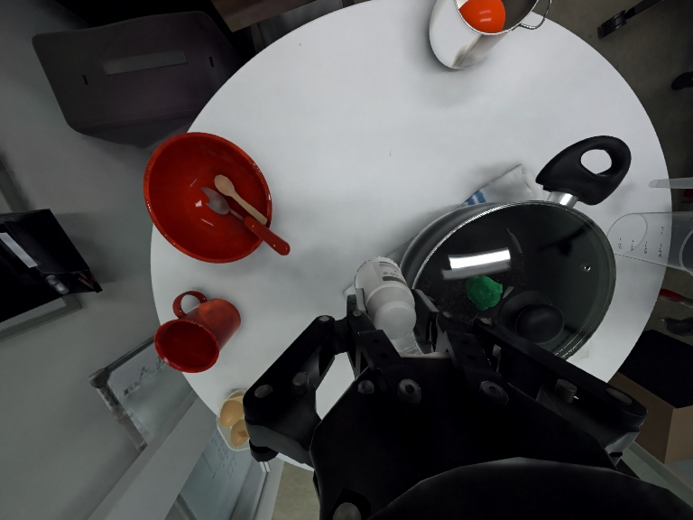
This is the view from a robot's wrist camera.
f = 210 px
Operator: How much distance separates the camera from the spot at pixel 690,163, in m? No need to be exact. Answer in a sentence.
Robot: Looking through the camera, the spot at pixel 690,163 is about 0.96m away.
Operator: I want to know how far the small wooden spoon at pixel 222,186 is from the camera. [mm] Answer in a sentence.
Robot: Looking through the camera, the small wooden spoon at pixel 222,186 is about 300mm away.
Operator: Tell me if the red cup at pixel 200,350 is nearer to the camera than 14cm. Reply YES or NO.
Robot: NO.
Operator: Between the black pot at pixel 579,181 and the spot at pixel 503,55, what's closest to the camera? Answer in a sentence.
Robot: Measured from the camera, the closer of the black pot at pixel 579,181 and the spot at pixel 503,55 is the black pot at pixel 579,181.
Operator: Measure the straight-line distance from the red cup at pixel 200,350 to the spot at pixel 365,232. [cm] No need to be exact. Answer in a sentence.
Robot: The spot at pixel 365,232 lies at a distance from the red cup at pixel 200,350 of about 33cm.
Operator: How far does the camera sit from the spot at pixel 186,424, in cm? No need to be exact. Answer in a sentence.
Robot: Relative to the camera, the spot at pixel 186,424 sits at a depth of 61cm.
